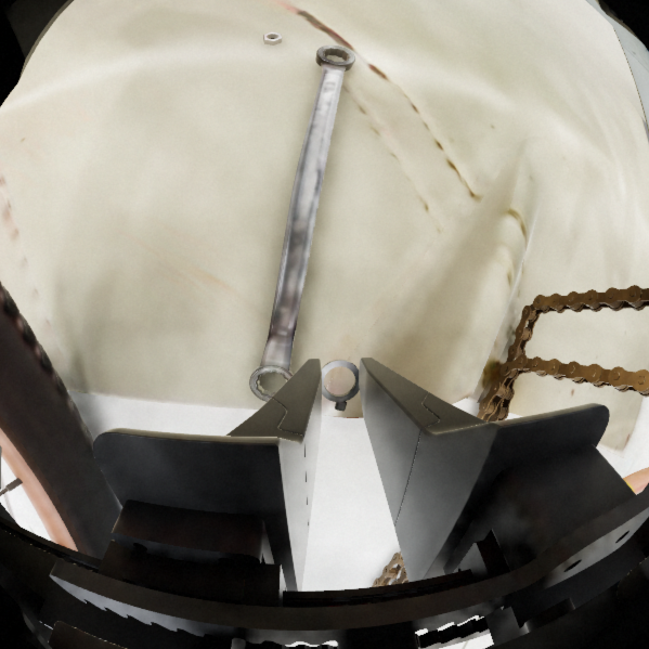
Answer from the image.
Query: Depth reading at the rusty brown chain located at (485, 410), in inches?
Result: approx. 6.4 inches
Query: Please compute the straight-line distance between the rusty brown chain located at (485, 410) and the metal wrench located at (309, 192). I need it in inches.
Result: approx. 5.9 inches
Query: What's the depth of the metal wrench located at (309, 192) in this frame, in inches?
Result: approx. 5.4 inches
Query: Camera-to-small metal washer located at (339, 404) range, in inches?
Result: approx. 4.4 inches
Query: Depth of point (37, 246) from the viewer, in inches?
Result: approx. 5.2 inches
